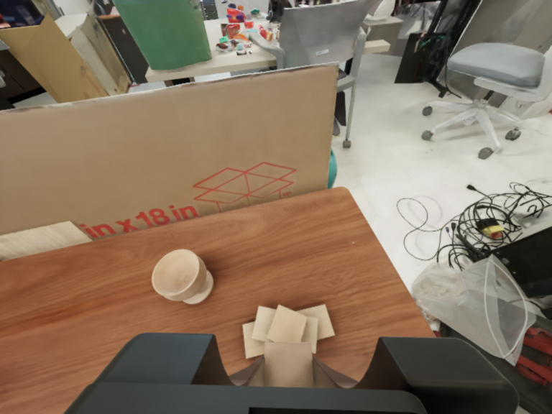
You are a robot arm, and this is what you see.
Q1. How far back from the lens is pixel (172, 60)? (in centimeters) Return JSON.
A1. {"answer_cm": 100.2}

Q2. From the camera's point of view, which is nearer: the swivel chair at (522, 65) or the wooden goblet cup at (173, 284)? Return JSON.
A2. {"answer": "wooden goblet cup"}

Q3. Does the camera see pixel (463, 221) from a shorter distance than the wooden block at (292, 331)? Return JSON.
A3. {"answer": false}

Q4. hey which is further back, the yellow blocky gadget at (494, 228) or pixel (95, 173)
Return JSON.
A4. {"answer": "yellow blocky gadget at (494, 228)"}

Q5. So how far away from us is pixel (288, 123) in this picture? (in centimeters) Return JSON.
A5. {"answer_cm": 25.6}

